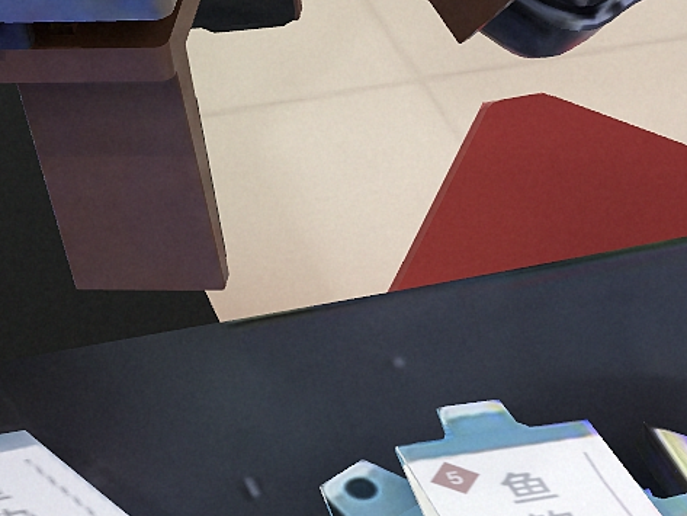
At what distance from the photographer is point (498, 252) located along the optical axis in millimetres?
1162

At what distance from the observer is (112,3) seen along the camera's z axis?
322 millimetres

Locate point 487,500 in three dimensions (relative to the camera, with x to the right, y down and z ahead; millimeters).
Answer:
(36, 60, 568)

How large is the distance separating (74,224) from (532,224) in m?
0.81

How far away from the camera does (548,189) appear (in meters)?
1.20

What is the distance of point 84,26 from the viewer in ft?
1.11

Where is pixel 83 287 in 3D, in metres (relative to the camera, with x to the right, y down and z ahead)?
(-0.045, 0.005, 0.397)

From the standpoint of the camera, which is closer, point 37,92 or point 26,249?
point 37,92

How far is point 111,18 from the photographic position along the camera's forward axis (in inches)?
12.75

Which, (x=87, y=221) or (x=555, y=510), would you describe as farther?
(x=555, y=510)

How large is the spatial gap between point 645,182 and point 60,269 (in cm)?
31.5

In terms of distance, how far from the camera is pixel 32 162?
1.22 meters

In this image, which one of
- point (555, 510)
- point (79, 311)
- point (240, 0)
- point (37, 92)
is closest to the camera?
point (37, 92)

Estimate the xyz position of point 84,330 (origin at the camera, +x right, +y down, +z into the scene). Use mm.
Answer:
(-129, 36, 1137)

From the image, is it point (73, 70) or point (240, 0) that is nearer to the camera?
point (73, 70)

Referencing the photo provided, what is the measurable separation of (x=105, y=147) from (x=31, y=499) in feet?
0.61

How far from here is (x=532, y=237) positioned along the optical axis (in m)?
1.17

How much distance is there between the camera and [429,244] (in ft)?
3.80

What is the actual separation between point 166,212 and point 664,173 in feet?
2.86

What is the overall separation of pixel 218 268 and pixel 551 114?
87.4cm

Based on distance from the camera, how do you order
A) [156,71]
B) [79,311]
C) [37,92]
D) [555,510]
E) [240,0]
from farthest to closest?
1. [79,311]
2. [555,510]
3. [240,0]
4. [37,92]
5. [156,71]

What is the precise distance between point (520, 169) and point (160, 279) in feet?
2.72

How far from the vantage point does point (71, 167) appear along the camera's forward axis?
377 millimetres
